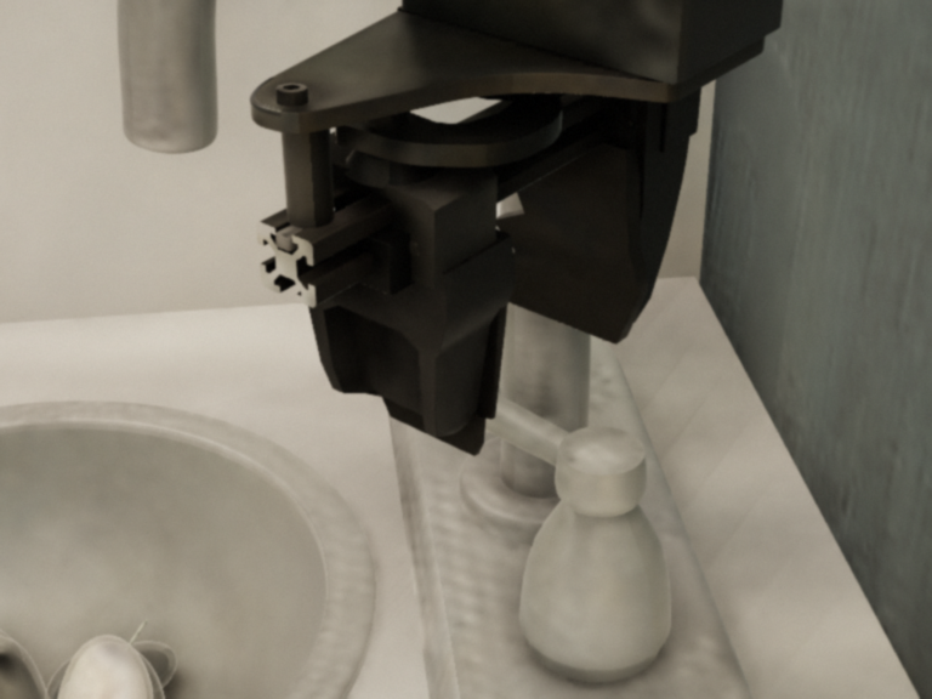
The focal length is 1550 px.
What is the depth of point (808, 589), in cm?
33.6
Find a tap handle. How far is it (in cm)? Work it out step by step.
Pixel: (592, 550)
Endpoints: (564, 430), (609, 680)
Size in pixels = √((609 - 564)² + (680 - 430)²) = 254 px
Physical size ≈ 4.8 cm
Depth = focal length × physical size / size in pixels = 1550 × 4.8 / 254 = 29.3 cm
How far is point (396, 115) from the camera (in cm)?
20.9
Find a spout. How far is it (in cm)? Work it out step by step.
Pixel: (178, 46)
Endpoints: (120, 77), (216, 75)
Size in pixels = √((216 - 120)² + (77 - 75)²) = 96 px
Physical size ≈ 1.9 cm
Depth = focal length × physical size / size in pixels = 1550 × 1.9 / 96 = 30.7 cm
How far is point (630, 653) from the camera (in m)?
0.29
